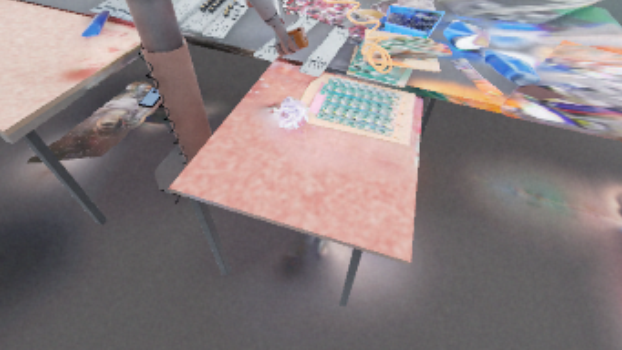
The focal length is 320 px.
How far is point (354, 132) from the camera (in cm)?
128.8
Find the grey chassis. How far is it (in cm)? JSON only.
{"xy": [327, 50], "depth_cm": 164.6}
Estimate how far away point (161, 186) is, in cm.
179.5
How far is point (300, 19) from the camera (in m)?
1.846
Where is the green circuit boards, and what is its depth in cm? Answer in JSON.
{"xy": [342, 110], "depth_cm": 135.8}
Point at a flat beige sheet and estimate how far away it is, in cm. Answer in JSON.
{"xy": [400, 128], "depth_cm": 134.1}
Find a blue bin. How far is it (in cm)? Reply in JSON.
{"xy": [425, 26], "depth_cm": 182.2}
